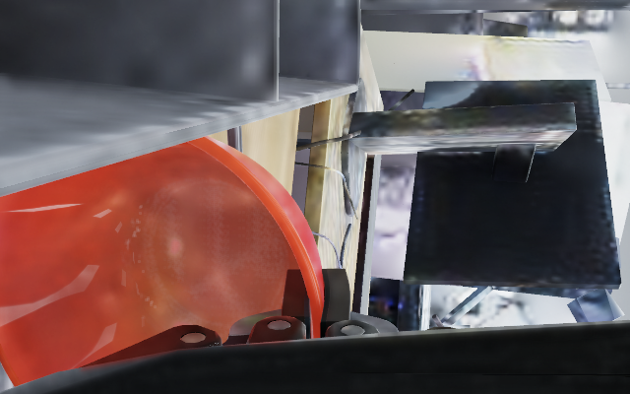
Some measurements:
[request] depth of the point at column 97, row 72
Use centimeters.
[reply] roughly 15.6 centimeters
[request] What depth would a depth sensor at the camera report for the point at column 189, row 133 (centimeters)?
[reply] roughly 10.1 centimeters
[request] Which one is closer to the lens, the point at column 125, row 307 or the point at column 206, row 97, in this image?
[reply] the point at column 206, row 97
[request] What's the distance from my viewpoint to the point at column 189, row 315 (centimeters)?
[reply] roughly 26.0 centimeters
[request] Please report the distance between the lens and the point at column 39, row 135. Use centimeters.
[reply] roughly 7.9 centimeters
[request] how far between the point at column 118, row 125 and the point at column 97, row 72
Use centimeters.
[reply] roughly 6.9 centimeters
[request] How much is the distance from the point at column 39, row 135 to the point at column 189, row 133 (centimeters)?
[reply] roughly 2.5 centimeters
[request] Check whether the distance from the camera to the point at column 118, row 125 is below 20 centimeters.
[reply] yes
